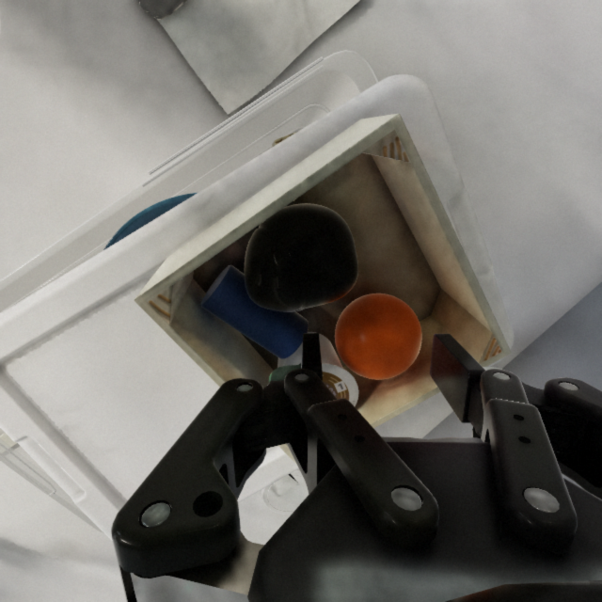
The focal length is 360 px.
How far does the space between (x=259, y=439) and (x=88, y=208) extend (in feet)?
0.919

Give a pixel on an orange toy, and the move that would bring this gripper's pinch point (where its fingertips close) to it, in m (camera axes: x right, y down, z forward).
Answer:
(362, 330), offset (-0.002, -0.008, 0.020)

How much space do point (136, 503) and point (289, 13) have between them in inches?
12.90

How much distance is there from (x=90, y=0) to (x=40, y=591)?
63.1cm

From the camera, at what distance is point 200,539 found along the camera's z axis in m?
0.067

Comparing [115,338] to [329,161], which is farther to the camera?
[115,338]

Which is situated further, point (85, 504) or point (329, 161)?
point (85, 504)

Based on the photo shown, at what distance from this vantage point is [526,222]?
358mm

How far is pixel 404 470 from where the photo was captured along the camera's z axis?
75 mm

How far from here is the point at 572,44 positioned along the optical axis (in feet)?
1.008

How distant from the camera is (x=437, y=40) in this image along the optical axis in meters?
0.294

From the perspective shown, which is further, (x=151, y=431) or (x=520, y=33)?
(x=520, y=33)

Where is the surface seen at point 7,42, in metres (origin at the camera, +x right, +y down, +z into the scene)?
(-0.212, -0.186, 0.260)

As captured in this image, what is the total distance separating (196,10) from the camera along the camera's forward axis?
26.4cm

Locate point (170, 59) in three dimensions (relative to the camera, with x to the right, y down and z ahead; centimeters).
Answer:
(-10.0, -18.5, 27.6)

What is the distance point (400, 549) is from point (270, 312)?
143mm

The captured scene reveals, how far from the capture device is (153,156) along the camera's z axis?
11.71 inches

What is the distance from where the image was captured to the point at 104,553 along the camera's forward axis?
44.0cm
